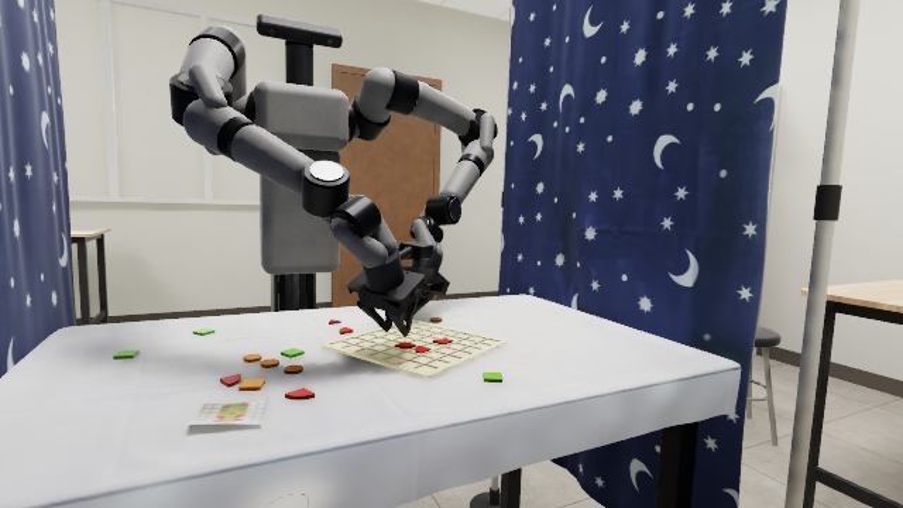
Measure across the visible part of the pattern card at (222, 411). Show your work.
Real size ≈ 7.3 cm
Edges: (199, 411), (266, 411)
Size in the image = 266 − 199 = 67 px
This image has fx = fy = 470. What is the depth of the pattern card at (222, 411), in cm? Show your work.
Distance = focal length × real size ÷ size in the image = 470 × 7.3 ÷ 67 = 51.2 cm
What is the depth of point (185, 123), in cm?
68.4
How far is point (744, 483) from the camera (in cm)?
172.2
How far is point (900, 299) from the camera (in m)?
1.347
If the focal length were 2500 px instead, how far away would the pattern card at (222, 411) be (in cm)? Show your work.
Distance = focal length × real size ÷ size in the image = 2500 × 7.3 ÷ 67 = 272.4 cm
